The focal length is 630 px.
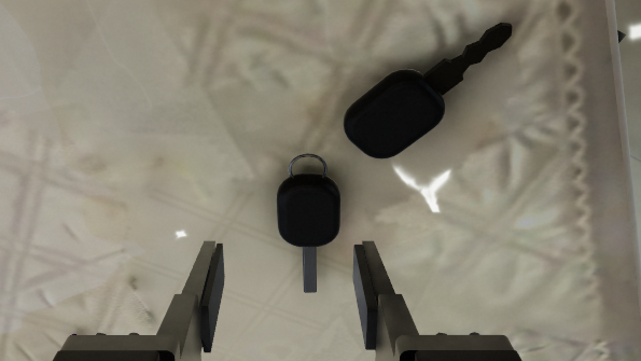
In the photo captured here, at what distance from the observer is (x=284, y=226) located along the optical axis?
25.6 centimetres

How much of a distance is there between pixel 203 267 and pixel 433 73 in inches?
4.01

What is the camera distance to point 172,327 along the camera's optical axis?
0.163 metres

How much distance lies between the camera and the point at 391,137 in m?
0.230

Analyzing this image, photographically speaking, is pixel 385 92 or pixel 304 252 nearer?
pixel 385 92

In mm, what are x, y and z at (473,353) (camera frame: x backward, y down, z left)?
(-145, 39, -35)

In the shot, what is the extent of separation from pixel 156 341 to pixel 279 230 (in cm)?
11.6

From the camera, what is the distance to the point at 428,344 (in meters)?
0.148

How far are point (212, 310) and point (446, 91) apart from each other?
0.109 meters

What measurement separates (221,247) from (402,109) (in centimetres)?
7.9

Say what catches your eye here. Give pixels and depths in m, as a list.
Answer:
- black car key [394,128]: 0.228 m
- black key fob [315,195]: 0.246 m

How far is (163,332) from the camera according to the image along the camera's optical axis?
0.527 feet

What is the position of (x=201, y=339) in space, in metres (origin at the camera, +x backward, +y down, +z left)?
(-0.181, 0.046, 0.034)

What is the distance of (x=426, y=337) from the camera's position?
0.150 m

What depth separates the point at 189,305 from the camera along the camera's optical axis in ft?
0.567

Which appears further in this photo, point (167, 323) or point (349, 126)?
point (349, 126)

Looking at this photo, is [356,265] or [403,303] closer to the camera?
[403,303]

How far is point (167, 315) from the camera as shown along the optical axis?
16.8 centimetres
